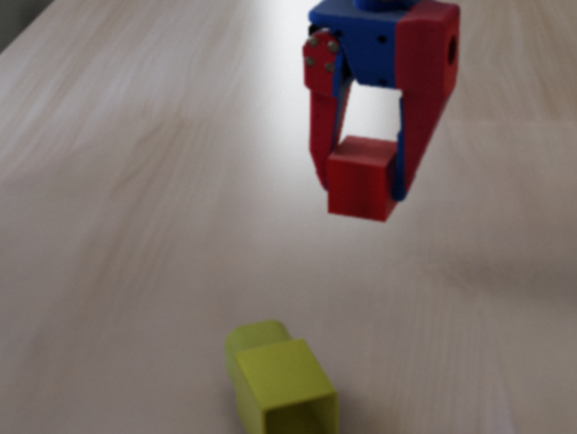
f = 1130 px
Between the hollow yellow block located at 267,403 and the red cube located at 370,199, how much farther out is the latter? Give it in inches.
Around 5 inches

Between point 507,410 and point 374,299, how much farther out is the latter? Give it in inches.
Around 3 inches

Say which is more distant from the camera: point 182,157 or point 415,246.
Point 182,157

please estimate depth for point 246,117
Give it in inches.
Around 30 inches

